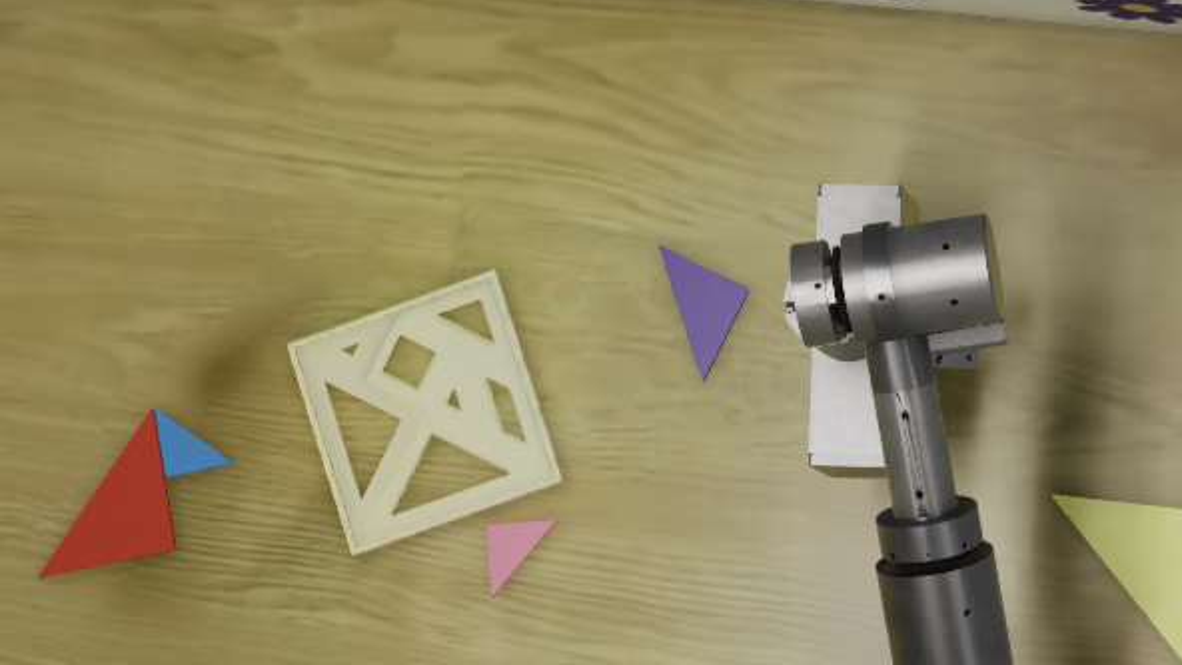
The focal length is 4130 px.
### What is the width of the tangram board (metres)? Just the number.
0.13

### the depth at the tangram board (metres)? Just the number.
2.36

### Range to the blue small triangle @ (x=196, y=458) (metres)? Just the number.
2.38

